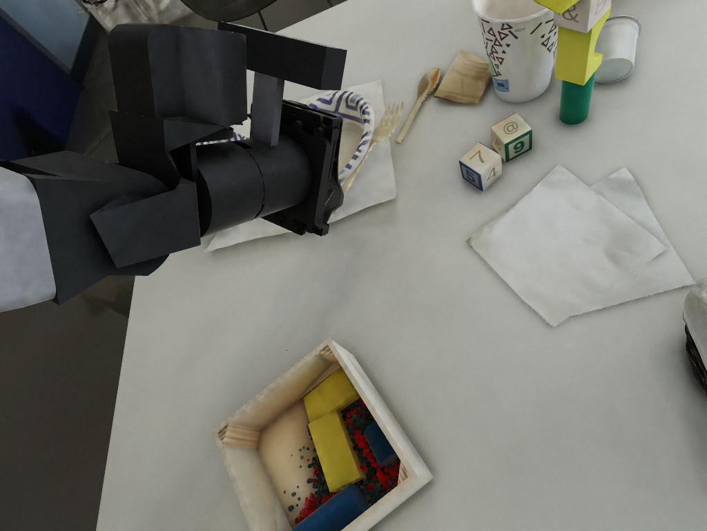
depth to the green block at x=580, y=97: 41.5 cm
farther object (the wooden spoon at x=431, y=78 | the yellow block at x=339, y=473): the wooden spoon
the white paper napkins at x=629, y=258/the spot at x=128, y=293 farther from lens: the spot at x=128, y=293
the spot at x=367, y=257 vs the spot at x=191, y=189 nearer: the spot at x=191, y=189
